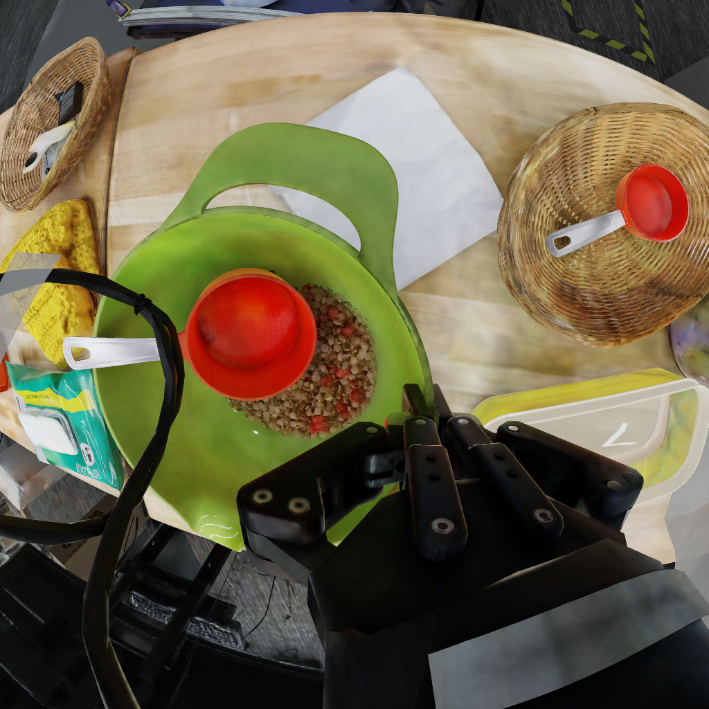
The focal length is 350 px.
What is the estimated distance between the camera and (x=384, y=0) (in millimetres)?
321

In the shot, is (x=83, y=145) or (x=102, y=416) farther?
(x=102, y=416)

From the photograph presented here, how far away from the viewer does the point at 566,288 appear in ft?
0.743

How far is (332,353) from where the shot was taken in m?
0.216

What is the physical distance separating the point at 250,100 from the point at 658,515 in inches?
25.58

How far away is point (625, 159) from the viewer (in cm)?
19.4

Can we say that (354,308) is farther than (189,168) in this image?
No

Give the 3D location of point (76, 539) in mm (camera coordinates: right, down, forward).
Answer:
(-72, 48, 61)

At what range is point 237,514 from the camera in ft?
0.673

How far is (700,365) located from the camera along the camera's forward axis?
0.664 feet

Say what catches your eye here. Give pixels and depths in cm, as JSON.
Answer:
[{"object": "wicker basket", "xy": [92, 118], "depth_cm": 22.4}, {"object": "small red measuring cup", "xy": [651, 213], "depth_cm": 20.1}, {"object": "green bowl", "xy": [286, 245], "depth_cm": 18.7}]

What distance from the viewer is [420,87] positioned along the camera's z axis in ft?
0.723

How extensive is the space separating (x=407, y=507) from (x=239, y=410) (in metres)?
0.187

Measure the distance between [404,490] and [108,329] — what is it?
176mm

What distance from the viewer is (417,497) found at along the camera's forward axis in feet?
0.260

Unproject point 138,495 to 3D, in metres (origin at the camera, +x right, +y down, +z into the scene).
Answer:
(-0.067, 0.044, 0.089)

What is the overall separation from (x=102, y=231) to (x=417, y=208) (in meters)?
0.327
